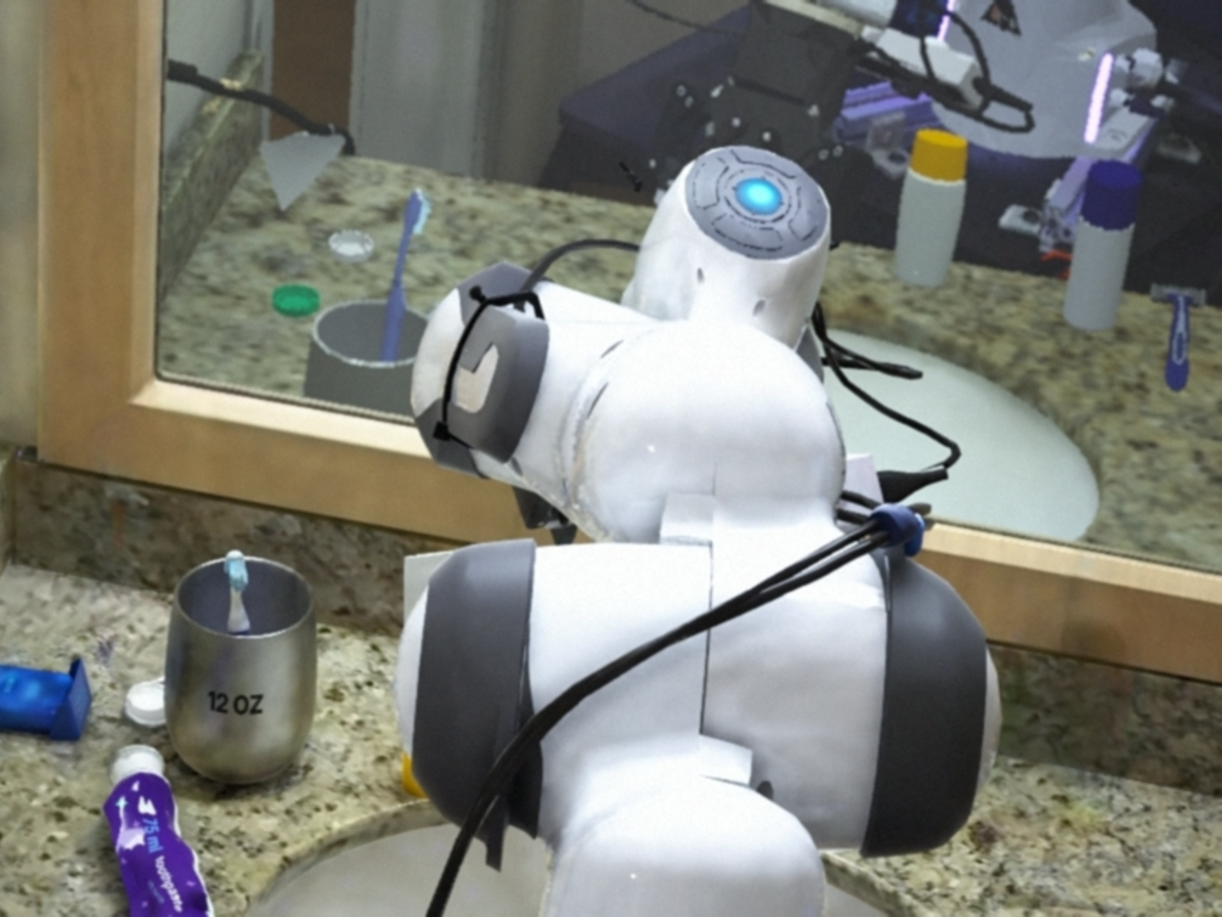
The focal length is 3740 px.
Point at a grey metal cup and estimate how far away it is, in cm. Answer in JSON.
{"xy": [222, 709], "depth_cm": 209.0}
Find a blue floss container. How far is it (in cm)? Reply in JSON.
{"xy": [66, 704], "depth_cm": 214.1}
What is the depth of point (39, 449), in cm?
224.3
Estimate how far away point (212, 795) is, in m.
2.124
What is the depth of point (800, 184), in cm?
173.2
